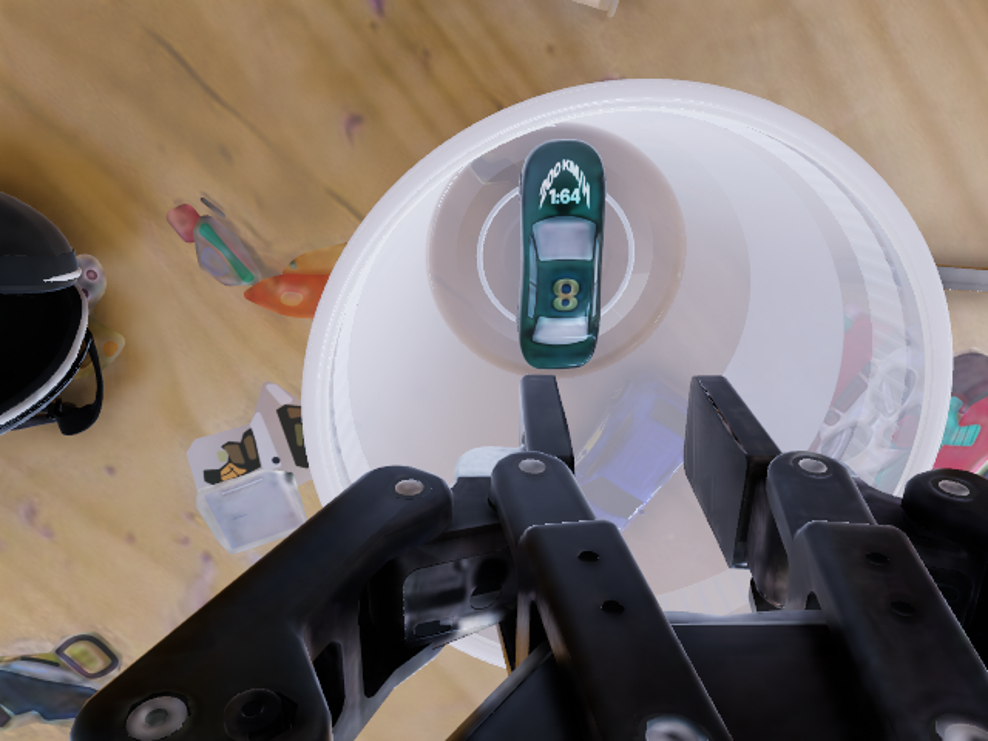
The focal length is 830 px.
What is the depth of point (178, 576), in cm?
31.9
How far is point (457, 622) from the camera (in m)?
0.121
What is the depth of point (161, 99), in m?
0.258
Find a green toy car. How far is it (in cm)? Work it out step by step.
Pixel: (564, 247)
Edges: (558, 368), (563, 139)
Span in the image = sqrt((563 - 558)^2 + (368 - 139)^2) = 229 px
True span ≈ 7.3 cm
Distance = focal length * true span / span in the image = 830 * 7.3 / 229 = 26.5 cm
